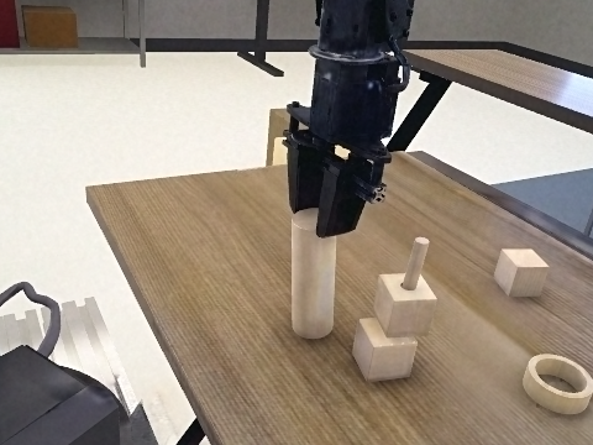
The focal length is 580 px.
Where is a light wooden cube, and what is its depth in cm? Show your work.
Pixel: (394, 355)
Opposite edges: (353, 346), (413, 357)
Apparent size = √((413 − 353)² + (357 − 346)²) = 61 px
Physical size ≈ 4.1 cm
Distance from the camera = focal length × physical size / apparent size = 580 × 4.1 / 61 = 39.0 cm
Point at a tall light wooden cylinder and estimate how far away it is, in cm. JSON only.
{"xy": [313, 256], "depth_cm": 37.4}
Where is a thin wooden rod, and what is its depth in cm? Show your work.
Pixel: (418, 247)
Opposite edges: (407, 290), (423, 237)
Apparent size = √((423 − 407)² + (290 − 237)²) = 55 px
Physical size ≈ 3.7 cm
Distance from the camera = focal length × physical size / apparent size = 580 × 3.7 / 55 = 39.0 cm
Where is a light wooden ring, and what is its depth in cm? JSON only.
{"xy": [531, 378], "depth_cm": 38.0}
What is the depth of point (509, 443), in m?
0.346
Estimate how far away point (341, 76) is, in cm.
32.3
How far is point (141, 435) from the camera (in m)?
0.307
